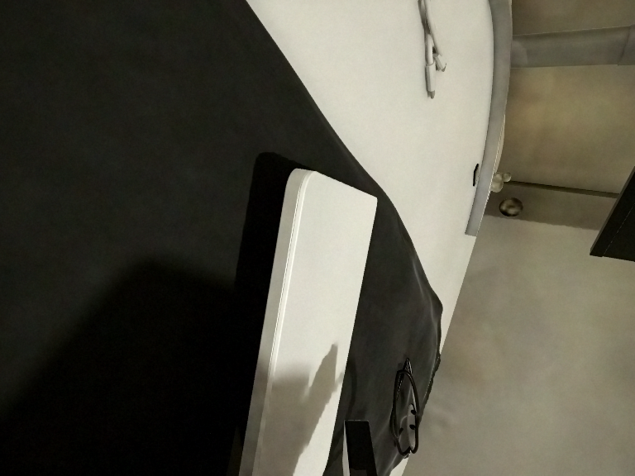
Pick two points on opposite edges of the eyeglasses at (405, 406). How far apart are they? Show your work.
Physical span: about 2.7 cm
Edge pixels: (392, 406), (419, 406)
Span in pixels = 419 - 392 = 27 px
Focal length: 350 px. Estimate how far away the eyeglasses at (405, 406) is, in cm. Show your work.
Distance from the camera = focal length * physical span / span in pixels = 350 * 2.7 / 27 = 35.0 cm
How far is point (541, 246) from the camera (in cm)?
87.1
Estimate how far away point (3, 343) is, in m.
0.07
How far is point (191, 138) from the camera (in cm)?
9.3
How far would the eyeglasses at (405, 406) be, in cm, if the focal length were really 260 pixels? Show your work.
Distance from the camera = focal length * physical span / span in pixels = 260 * 2.7 / 27 = 26.0 cm
